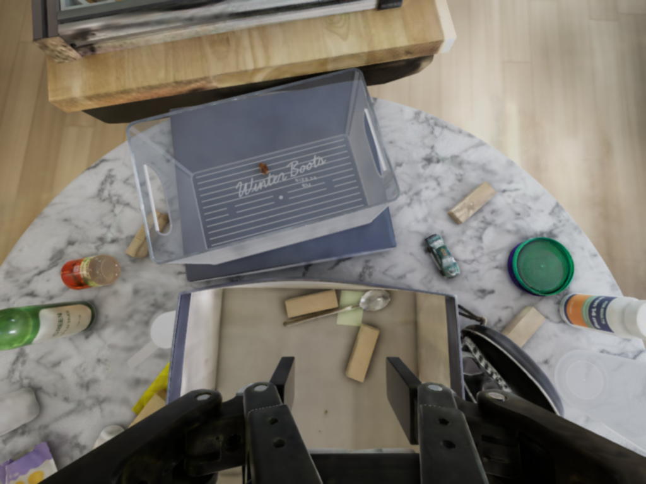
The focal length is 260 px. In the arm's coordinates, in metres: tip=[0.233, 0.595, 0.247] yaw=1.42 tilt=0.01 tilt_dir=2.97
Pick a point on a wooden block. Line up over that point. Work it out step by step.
Wooden block: at (358, 354)
Where the gripper would land: (328, 309)
Offset right in the image ≈ 0.042 m
Offset up in the image ≈ -0.060 m
Image right, in the arm's axes = (cos(yaw), sin(yaw)) = (cos(1.42), sin(1.42)) = (0.150, 0.989)
Image up, in the arm's axes = (-sin(yaw), cos(yaw)) = (-0.989, 0.150)
Move = offset right * image right + offset up * image up = 0.042 * (0.150, 0.989) + (-0.060) * (-0.989, 0.150) = (0.066, 0.033) m
Target = tip + move = (0.233, 0.595) + (0.066, 0.033) = (0.299, 0.628) m
Distance to move = sqrt(0.066^2 + 0.033^2) = 0.074 m
Lined up already (within 0.02 m)? 0.074 >= 0.02, so no
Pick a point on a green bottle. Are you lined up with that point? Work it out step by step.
Green bottle: at (37, 320)
Where the gripper would land: (328, 309)
Offset right in the image ≈ -0.355 m
Offset up in the image ≈ -0.001 m
Image right, in the arm's axes = (cos(yaw), sin(yaw)) = (cos(1.42), sin(1.42)) = (0.150, 0.989)
Image up, in the arm's axes = (-sin(yaw), cos(yaw)) = (-0.989, 0.150)
Move = offset right * image right + offset up * image up = -0.355 * (0.150, 0.989) + (-0.001) * (-0.989, 0.150) = (-0.052, -0.351) m
Target = tip + move = (0.233, 0.595) + (-0.052, -0.351) = (0.181, 0.244) m
Distance to move = sqrt((-0.052)^2 + (-0.351)^2) = 0.355 m
Lined up (within 0.02 m)? 0.355 >= 0.02, so no
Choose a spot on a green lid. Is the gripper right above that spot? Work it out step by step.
Green lid: at (535, 268)
Where the gripper would land: (328, 309)
Offset right in the image ≈ 0.315 m
Offset up in the image ≈ 0.062 m
Image right, in the arm's axes = (cos(yaw), sin(yaw)) = (cos(1.42), sin(1.42)) = (0.150, 0.989)
Image up, in the arm's axes = (-sin(yaw), cos(yaw)) = (-0.989, 0.150)
Move = offset right * image right + offset up * image up = 0.315 * (0.150, 0.989) + 0.062 * (-0.989, 0.150) = (-0.014, 0.321) m
Target = tip + move = (0.233, 0.595) + (-0.014, 0.321) = (0.219, 0.916) m
Distance to move = sqrt((-0.014)^2 + 0.321^2) = 0.321 m
Lined up (within 0.02 m)? 0.321 >= 0.02, so no
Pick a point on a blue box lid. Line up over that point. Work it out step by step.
Blue box lid: at (358, 241)
Where the gripper would land: (328, 309)
Offset right in the image ≈ 0.043 m
Offset up in the image ≈ 0.101 m
Image right, in the arm's axes = (cos(yaw), sin(yaw)) = (cos(1.42), sin(1.42)) = (0.150, 0.989)
Image up, in the arm's axes = (-sin(yaw), cos(yaw)) = (-0.989, 0.150)
Move = offset right * image right + offset up * image up = 0.043 * (0.150, 0.989) + 0.101 * (-0.989, 0.150) = (-0.093, 0.058) m
Target = tip + move = (0.233, 0.595) + (-0.093, 0.058) = (0.140, 0.653) m
Distance to move = sqrt((-0.093)^2 + 0.058^2) = 0.110 m
Lined up already (within 0.02 m)? 0.110 >= 0.02, so no
